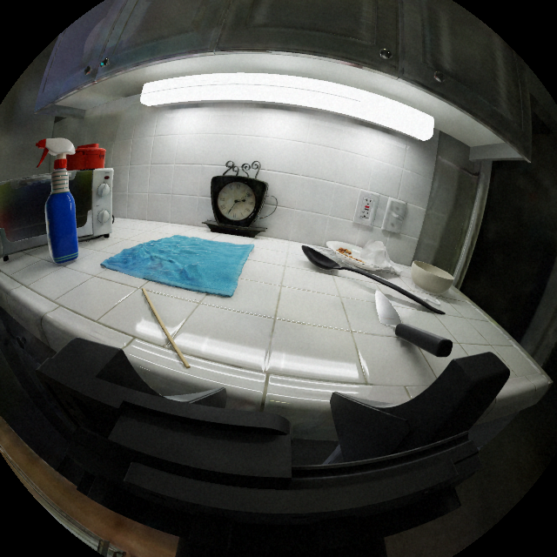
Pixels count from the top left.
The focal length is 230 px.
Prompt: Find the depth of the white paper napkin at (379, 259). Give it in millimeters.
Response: Approx. 563 millimetres

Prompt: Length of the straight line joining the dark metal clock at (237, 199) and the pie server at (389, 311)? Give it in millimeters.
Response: Approx. 532 millimetres

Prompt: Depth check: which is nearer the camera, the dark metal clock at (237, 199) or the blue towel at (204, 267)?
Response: The blue towel

